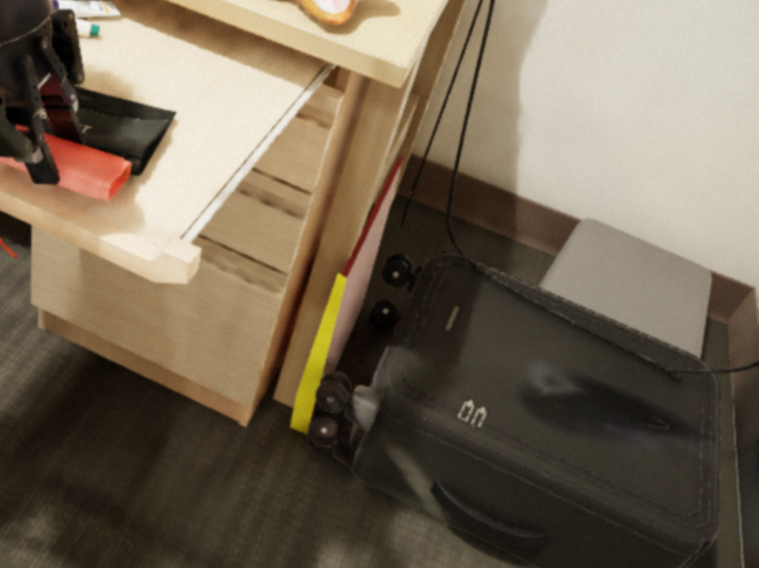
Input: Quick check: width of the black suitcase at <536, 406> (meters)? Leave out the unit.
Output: 0.51
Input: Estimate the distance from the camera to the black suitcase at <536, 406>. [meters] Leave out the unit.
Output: 1.24
